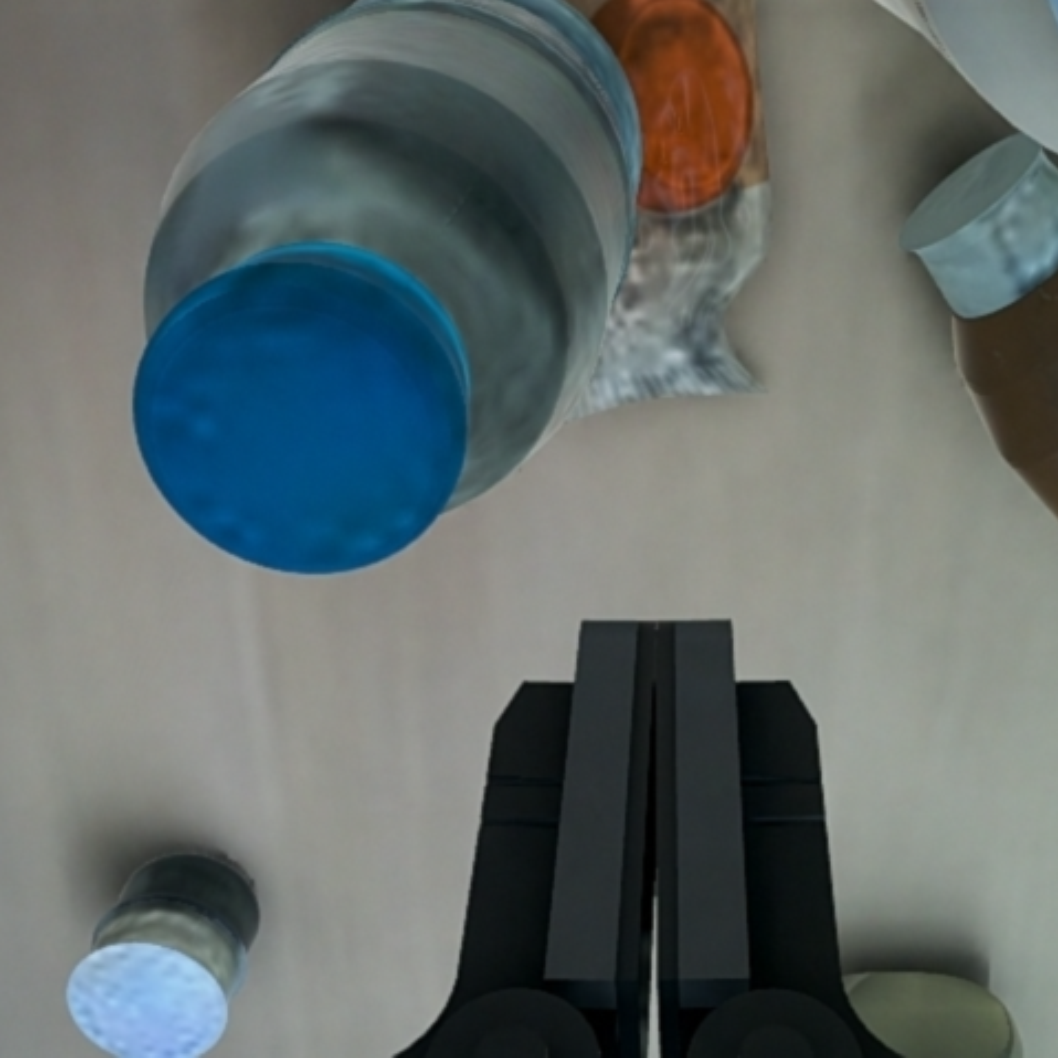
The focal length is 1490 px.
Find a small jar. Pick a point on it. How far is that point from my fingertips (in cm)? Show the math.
Where the fingertips would meet: at (658, 741), depth ~ 13.5 cm
Small jar: at (199, 959), depth ~ 34.9 cm
Ahead = object depth - fingertip depth = 34.9 - 13.5 = 21.4 cm
Right of the fingertips ~ -11.4 cm
Down from the fingertips ~ 8.2 cm
Distance = sqrt(ahead**2 + right**2 + down**2) = sqrt(21.4**2 + (-11.4)**2 + 8.2**2) = 25.6 cm
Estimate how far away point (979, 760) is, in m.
0.370
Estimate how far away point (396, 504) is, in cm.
16.2
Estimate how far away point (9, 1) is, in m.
0.290
